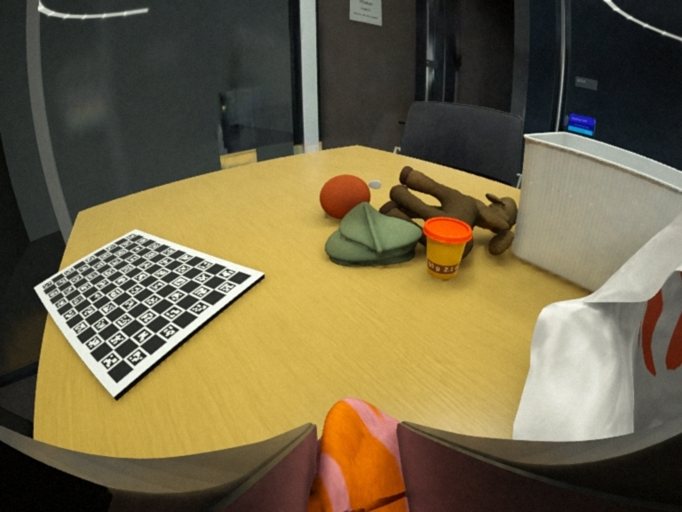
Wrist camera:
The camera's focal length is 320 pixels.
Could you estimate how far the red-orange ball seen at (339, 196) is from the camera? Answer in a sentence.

The depth of the red-orange ball seen at (339, 196) is 0.470 m.

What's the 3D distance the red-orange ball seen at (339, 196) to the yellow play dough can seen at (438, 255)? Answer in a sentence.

Measured in 3D, the distance from the red-orange ball seen at (339, 196) to the yellow play dough can seen at (438, 255) is 0.191 m.

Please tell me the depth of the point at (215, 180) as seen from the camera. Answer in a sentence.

The point at (215, 180) appears at a camera distance of 0.753 m.

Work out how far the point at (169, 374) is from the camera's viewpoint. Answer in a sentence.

From the lens, the point at (169, 374) is about 0.234 m away.

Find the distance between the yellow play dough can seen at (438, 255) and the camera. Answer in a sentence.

Relative to the camera, the yellow play dough can seen at (438, 255) sits at a depth of 0.340 m.

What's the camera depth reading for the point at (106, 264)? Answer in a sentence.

The point at (106, 264) lies at roughly 0.382 m from the camera.

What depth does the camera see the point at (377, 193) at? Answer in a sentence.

The camera sees the point at (377, 193) at a depth of 0.622 m.

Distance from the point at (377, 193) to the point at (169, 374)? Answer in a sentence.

The segment joining the point at (169, 374) and the point at (377, 193) has a length of 0.499 m.

